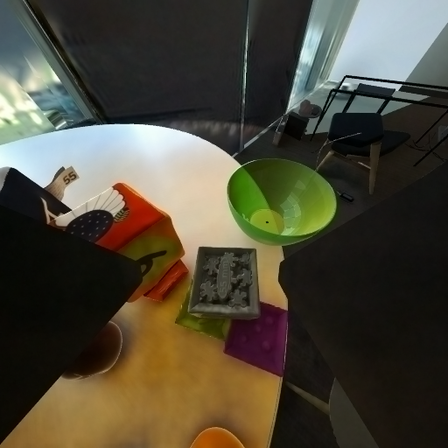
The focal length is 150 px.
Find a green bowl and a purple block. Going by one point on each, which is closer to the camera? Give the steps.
Green bowl: at (282, 207), depth ≈ 29.7 cm
Purple block: at (255, 341), depth ≈ 15.1 cm
Compare the depths: 15.1 < 29.7
Answer: purple block
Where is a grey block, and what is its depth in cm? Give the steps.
Pixel: (227, 288)
Edge pixels: (192, 281), (258, 284)
Size in pixels = √((258 - 192)² + (284 - 281)²) = 66 px
Physical size ≈ 5.3 cm
Distance from the camera = focal length · physical size / size in pixels = 150 · 5.3 / 66 = 12.0 cm
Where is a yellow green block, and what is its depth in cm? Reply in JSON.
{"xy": [206, 326], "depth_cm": 15.8}
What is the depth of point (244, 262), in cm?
13.6
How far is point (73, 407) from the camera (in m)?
0.163
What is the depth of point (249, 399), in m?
0.164
